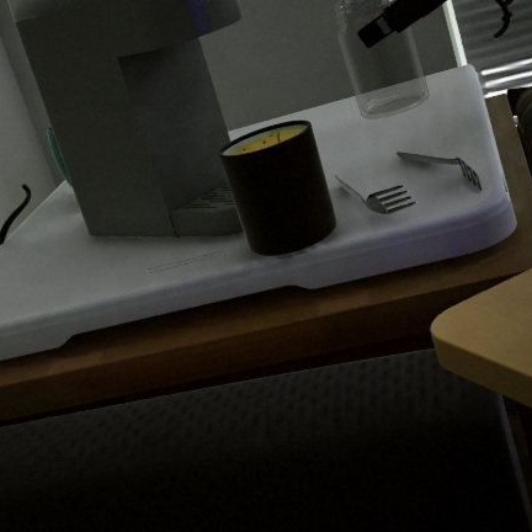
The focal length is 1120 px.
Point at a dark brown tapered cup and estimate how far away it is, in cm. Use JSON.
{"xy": [266, 203], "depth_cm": 98.3}
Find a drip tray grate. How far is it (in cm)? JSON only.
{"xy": [208, 203], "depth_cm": 114.2}
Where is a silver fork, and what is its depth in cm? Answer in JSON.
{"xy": [376, 205], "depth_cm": 100.6}
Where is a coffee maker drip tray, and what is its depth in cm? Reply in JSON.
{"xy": [223, 217], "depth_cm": 110.1}
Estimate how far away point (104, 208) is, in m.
1.237
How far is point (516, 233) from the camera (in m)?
0.992
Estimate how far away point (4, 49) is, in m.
2.076
